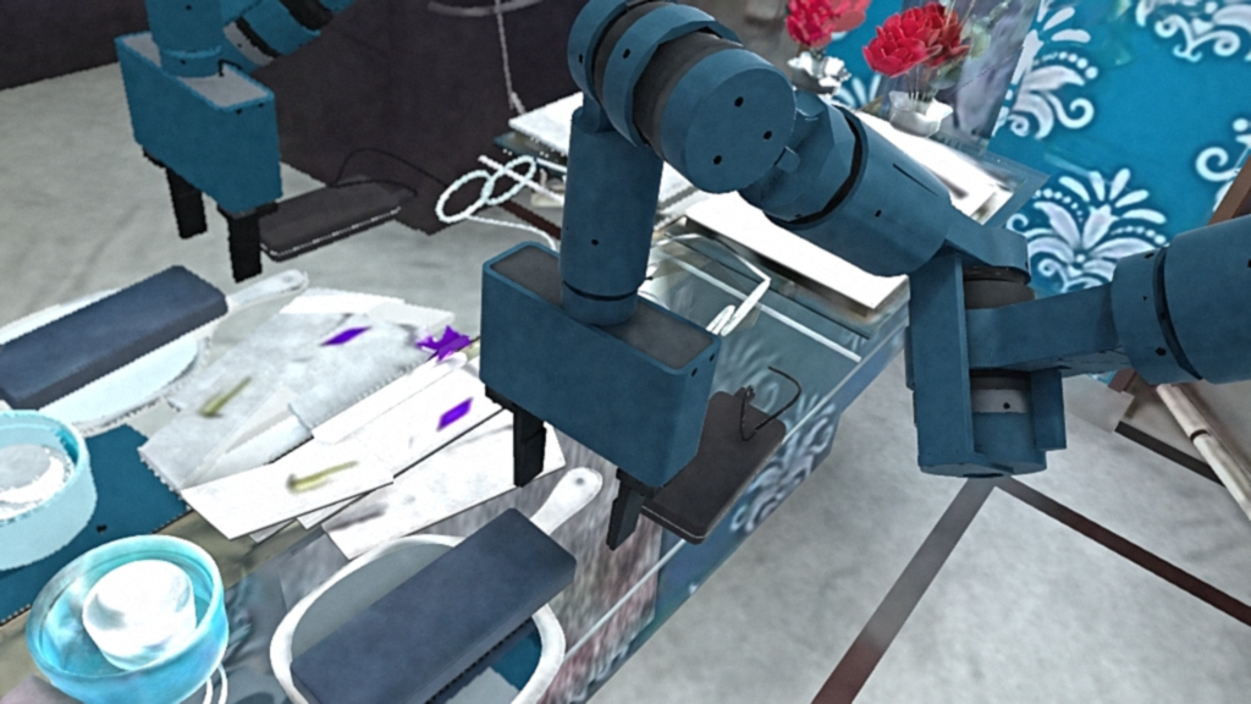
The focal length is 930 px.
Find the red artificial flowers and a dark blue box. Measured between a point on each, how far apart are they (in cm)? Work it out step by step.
Red artificial flowers: at (907, 44), depth: about 107.4 cm
Dark blue box: at (523, 570), depth: about 58.8 cm
Gap in the image plane: about 62.8 cm
Depth gap = 107.4 - 58.8 = 48.6 cm
Total distance = sqrt(gap in the image plane^2 + depth gap^2) = sqrt(62.8^2 + 48.6^2) = 79.4 cm
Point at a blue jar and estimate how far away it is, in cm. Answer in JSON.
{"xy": [133, 632], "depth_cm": 50.8}
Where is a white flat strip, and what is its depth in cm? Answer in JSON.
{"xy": [402, 388], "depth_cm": 70.7}
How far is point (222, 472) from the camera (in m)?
0.63
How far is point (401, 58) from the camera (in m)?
0.58
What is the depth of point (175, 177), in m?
0.49
